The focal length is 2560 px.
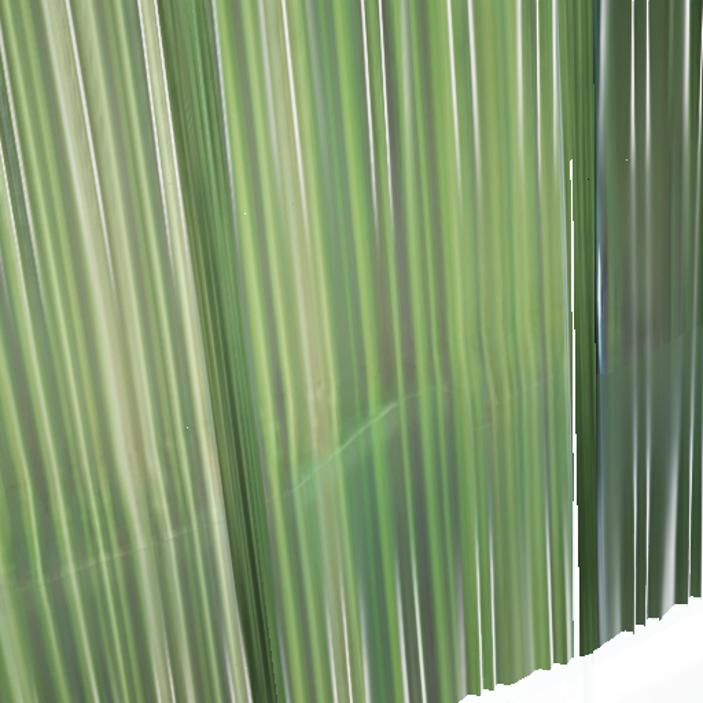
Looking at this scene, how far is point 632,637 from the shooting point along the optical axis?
4.176m

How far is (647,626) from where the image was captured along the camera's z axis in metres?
4.184

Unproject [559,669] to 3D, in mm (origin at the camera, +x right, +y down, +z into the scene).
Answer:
(334, 510, 4117)

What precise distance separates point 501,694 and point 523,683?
0.040 m

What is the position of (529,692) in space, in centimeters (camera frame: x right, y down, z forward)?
(28.6, 54.8, 411.8)

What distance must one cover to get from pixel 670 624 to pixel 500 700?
328mm

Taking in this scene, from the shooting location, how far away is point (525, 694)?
411.5 cm

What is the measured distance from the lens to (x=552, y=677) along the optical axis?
4121 mm

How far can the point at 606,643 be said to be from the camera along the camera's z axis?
4.153 m

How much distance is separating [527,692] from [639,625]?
0.221 m

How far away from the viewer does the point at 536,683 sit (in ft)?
13.490

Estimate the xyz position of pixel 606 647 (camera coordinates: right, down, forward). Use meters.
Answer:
(0.412, 0.479, 4.151)

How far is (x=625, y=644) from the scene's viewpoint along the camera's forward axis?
13.698 feet

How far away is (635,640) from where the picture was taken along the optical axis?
4184 mm

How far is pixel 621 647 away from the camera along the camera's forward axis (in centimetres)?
417.3
